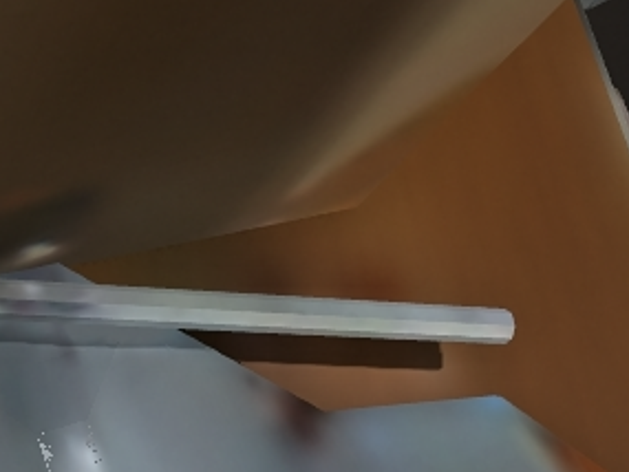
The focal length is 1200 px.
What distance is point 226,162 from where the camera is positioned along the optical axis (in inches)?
8.17

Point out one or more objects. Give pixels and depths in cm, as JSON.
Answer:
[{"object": "white stick", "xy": [347, 320], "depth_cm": 22.8}]

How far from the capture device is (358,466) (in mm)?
226

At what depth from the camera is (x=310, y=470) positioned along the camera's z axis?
0.221m

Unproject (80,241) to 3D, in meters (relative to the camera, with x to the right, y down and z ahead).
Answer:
(-0.042, 0.001, 0.217)

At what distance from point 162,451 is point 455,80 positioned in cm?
8.4

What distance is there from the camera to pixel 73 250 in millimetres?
220

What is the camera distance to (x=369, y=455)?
22.8 centimetres

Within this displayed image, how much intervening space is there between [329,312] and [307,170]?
0.088 ft

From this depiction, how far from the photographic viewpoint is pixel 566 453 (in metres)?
0.248

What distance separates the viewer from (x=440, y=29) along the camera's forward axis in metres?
0.190

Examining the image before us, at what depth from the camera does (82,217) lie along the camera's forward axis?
8.11 inches

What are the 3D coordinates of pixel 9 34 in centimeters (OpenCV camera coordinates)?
(-3.7, -2.4, 14.2)
